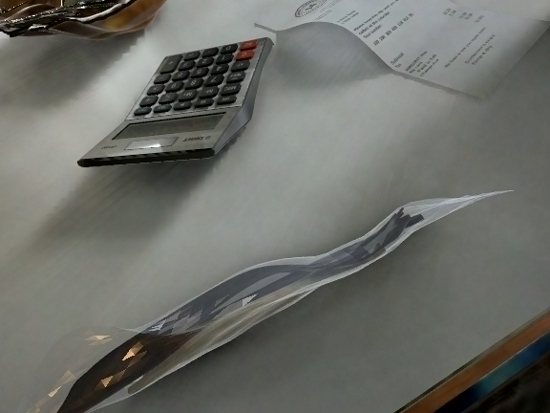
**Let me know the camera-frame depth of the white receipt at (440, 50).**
209 millimeters

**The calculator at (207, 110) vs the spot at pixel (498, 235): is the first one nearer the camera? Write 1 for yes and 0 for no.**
0

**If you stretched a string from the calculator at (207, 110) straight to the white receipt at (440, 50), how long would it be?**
163 millimeters

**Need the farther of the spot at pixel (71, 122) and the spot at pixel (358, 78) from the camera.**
the spot at pixel (71, 122)

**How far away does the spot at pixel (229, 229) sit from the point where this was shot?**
186 millimeters

